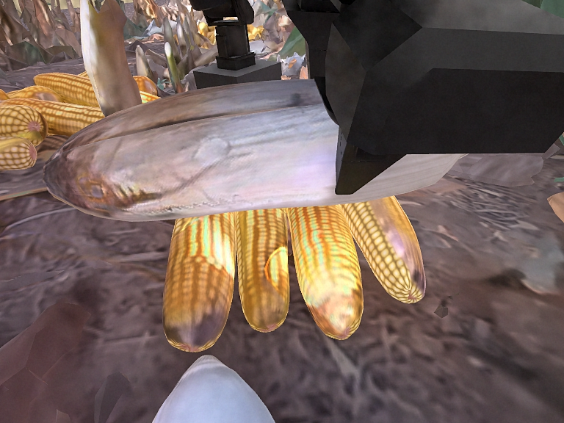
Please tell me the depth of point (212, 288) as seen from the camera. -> 19.4 cm
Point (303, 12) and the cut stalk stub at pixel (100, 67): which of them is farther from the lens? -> the cut stalk stub at pixel (100, 67)
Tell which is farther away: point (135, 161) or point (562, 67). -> point (135, 161)
